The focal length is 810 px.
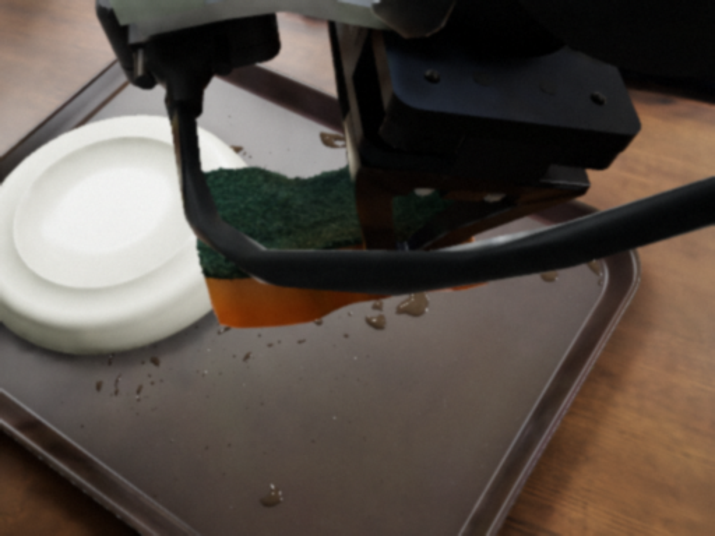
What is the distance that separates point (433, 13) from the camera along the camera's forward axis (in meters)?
0.116

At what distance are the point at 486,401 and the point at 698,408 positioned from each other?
11.2 cm

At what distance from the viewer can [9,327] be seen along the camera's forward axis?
48.4 cm

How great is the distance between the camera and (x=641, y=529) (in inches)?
15.54

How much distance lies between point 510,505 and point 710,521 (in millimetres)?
100

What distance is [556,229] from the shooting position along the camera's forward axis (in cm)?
9.4

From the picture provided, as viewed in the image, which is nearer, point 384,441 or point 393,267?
point 393,267

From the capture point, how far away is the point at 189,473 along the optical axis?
42.6cm

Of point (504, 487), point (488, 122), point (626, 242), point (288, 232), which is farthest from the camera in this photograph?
point (504, 487)

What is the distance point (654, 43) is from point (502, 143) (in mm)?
83

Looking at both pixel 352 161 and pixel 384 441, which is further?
pixel 384 441

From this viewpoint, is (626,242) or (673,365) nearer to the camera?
(626,242)

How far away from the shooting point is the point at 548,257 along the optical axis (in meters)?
0.095

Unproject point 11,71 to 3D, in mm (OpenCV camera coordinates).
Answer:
(-269, -152, 627)

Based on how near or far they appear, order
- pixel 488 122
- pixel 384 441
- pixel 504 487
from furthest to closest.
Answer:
pixel 384 441 → pixel 504 487 → pixel 488 122

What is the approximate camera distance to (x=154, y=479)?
426 mm

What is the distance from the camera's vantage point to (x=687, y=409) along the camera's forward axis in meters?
0.428

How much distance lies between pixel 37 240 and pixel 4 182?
60 millimetres

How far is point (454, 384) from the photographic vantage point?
1.454 feet

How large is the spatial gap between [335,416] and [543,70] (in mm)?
277

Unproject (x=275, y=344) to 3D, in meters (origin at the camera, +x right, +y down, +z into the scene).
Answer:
(-0.047, 0.044, 0.467)

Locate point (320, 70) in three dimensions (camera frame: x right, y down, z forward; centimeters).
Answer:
(-2.8, -14.7, 60.0)

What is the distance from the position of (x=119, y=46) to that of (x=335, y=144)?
355 mm
